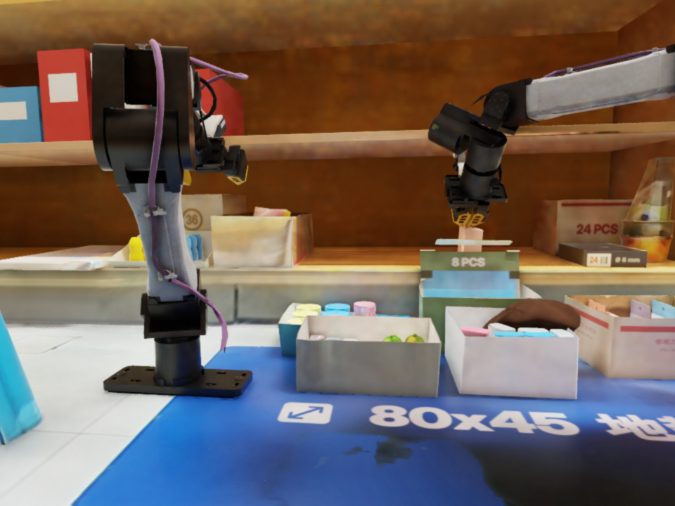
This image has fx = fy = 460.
Kindly provide the distance between the white open-top box at 526,356 and pixel 287,205. Measure in mm. Number only.
Answer:
845
depth check: the flat white packaging at 81,262 vs the white open-top box at 526,356, which is farther
Answer:
flat white packaging
Distance, the black display box at 596,255 to the flat white packaging at 81,262, in mm? Number only.
Answer:
1008
Can you estimate how far pixel 346,330 is from the cardboard box at 290,249, in mm? Number only.
Answer:
242
how far away is the black display box at 596,255 from the camera in this shot
Measure in mm. Number only.
Answer:
893
Is pixel 631,92 more in the foreground than pixel 97,343? (Y/N)
Answer:
Y
From the camera's point of view, which is nearer: the cardboard box at 290,249 or pixel 287,205?
Answer:
cardboard box at 290,249
